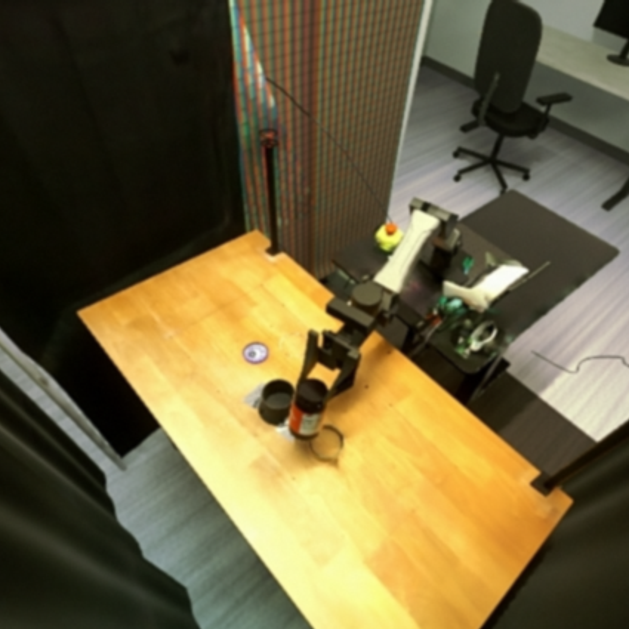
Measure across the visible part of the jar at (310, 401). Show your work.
Physical span ≈ 13.5 cm
Edge pixels: (302, 440), (315, 378)
Span in pixels = √((315 − 302)² + (440 − 378)²) = 63 px
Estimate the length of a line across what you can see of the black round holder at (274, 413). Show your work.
Physical span ≈ 11.0 cm
Edge pixels: (270, 424), (281, 379)
Span in pixels = √((281 − 270)² + (424 − 379)²) = 46 px
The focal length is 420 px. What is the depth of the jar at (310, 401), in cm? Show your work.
Depth = focal length × physical span / span in pixels = 420 × 13.5 / 63 = 90.0 cm
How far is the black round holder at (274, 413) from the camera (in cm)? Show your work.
Depth = focal length × physical span / span in pixels = 420 × 11.0 / 46 = 100.4 cm
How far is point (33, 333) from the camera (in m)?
1.142
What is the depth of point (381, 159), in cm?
205.5
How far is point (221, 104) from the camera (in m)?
1.243
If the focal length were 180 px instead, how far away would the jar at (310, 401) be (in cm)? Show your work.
Depth = focal length × physical span / span in pixels = 180 × 13.5 / 63 = 38.6 cm
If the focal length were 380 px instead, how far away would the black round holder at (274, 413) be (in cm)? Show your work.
Depth = focal length × physical span / span in pixels = 380 × 11.0 / 46 = 90.9 cm
